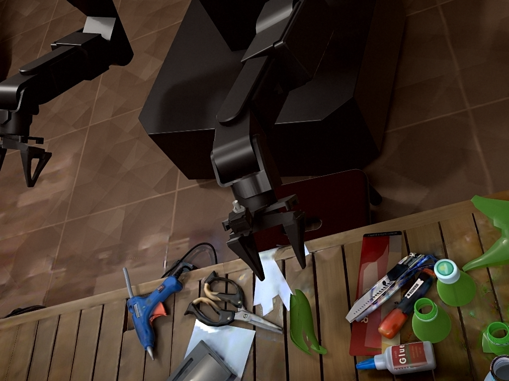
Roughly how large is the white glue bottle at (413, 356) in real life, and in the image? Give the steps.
Real span ≈ 6.4 cm
Edge pixels: (385, 361), (434, 354)
Span in pixels = √((434 − 385)² + (361 − 354)²) = 49 px
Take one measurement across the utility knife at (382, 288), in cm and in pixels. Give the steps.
Real span ≈ 14.7 cm
Edge pixels: (347, 314), (429, 255)
Span in pixels = √((429 − 347)² + (314 − 255)²) = 101 px
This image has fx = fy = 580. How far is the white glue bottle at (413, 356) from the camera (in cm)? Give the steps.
Distance = focal length × real span / span in pixels = 580 × 6.4 / 49 = 75.8 cm
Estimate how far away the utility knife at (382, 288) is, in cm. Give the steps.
Distance = focal length × real span / span in pixels = 580 × 14.7 / 101 = 84.4 cm
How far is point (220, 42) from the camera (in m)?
1.582
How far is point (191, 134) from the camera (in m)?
1.441
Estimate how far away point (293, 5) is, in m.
0.960
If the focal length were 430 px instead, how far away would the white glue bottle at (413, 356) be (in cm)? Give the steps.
Distance = focal length × real span / span in pixels = 430 × 6.4 / 49 = 56.2 cm
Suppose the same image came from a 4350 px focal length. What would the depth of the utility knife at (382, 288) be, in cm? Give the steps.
Distance = focal length × real span / span in pixels = 4350 × 14.7 / 101 = 633.1 cm
